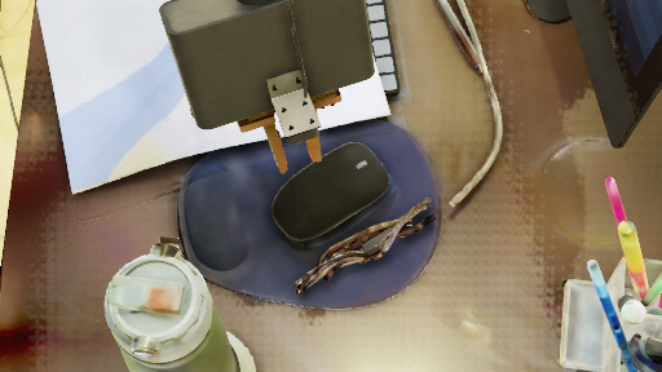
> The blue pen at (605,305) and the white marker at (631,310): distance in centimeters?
2
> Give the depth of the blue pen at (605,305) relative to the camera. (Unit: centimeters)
95
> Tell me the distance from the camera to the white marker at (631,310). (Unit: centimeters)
95
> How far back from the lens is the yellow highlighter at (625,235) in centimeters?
96
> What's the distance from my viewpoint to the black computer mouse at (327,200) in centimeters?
110
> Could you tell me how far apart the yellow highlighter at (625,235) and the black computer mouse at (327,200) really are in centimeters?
26
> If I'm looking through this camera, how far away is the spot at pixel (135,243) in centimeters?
112
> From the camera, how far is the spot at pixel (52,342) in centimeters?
108
